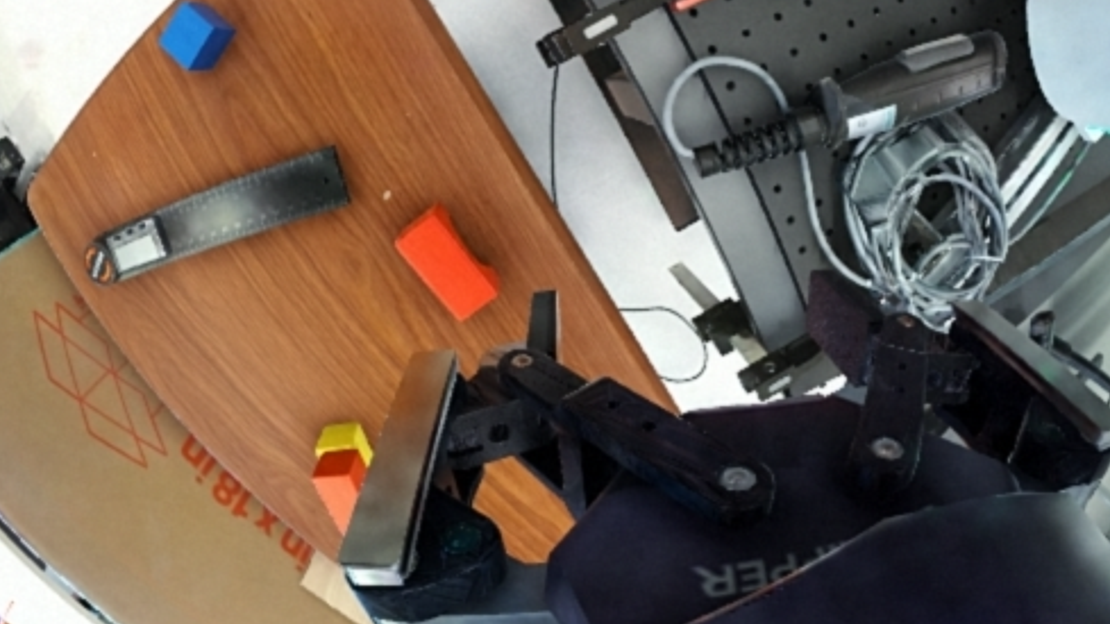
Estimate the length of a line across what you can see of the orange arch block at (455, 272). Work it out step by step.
Actual size ≈ 6.2 cm
Opposite edges: (414, 220), (482, 306)
Size in pixels = √((482 − 414)² + (306 − 220)²) = 110 px
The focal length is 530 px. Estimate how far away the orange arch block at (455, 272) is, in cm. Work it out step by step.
Depth = focal length × actual size ÷ size in pixels = 530 × 6.2 ÷ 110 = 29.9 cm
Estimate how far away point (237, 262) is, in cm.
28.9
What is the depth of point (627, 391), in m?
0.094
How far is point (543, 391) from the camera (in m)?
0.102
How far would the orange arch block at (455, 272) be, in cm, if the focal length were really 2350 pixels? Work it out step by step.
Depth = focal length × actual size ÷ size in pixels = 2350 × 6.2 ÷ 110 = 132.5 cm
